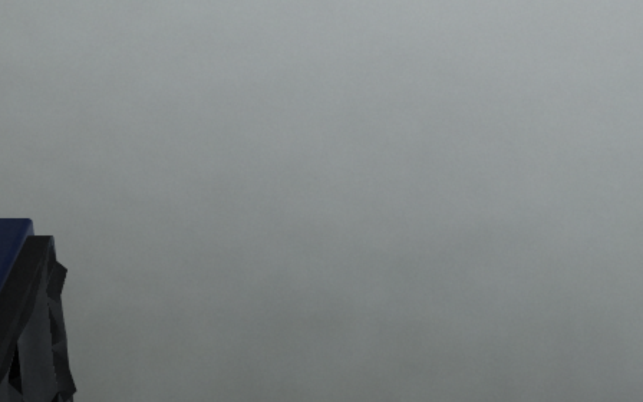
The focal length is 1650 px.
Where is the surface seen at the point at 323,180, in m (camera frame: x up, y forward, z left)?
(0.003, 0.255, 0.000)

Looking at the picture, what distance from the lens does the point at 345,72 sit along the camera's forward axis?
260 mm

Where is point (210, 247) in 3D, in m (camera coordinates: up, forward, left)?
(-0.007, 0.252, 0.017)

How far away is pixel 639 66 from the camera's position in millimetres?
261

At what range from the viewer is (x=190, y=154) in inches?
10.06

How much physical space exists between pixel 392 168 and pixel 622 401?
50 mm

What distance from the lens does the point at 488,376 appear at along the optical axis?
0.25 m

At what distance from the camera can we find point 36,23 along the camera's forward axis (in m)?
0.26

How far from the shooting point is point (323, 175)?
10.04 inches

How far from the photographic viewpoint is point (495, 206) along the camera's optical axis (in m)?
0.26

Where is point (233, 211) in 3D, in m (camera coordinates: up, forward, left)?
(-0.002, 0.253, 0.013)

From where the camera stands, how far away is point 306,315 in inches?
9.82

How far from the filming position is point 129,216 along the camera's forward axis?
0.25 meters
